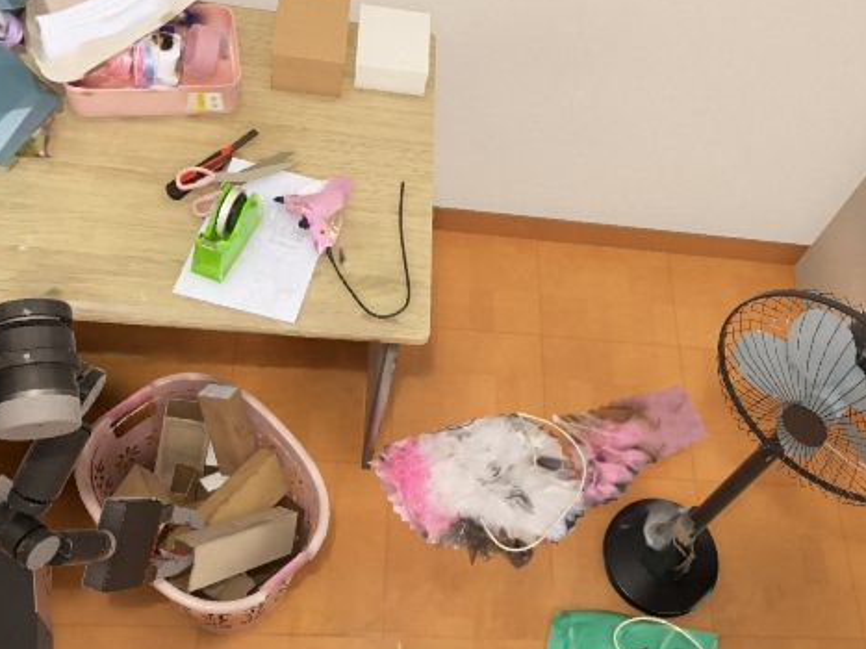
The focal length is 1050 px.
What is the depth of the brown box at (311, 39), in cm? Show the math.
Physical size ~ 14.2 cm
Edges: (273, 35), (346, 44)
Size in pixels = sqrt((346 - 273)**2 + (44 - 35)**2) = 74 px
Depth = focal length * physical size / size in pixels = 1050 * 14.2 / 74 = 201.5 cm
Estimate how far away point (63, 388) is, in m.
1.216
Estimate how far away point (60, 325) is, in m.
1.250
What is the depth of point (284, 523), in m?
2.098
